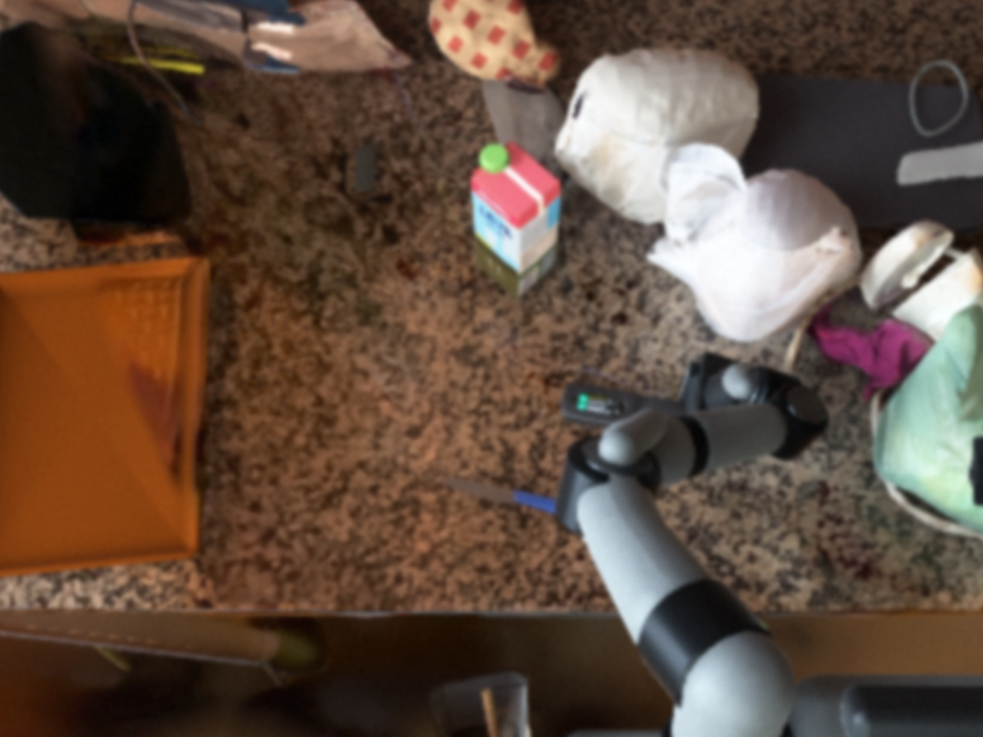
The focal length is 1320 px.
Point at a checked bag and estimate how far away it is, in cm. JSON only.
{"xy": [484, 27], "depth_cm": 176.9}
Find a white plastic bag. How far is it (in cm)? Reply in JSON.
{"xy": [759, 247], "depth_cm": 151.7}
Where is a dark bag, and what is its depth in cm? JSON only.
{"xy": [80, 167], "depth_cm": 170.6}
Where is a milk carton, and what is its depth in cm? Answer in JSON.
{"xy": [530, 213], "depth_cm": 152.3}
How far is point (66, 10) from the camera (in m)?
1.832
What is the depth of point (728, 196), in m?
1.600
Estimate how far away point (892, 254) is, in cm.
160.2
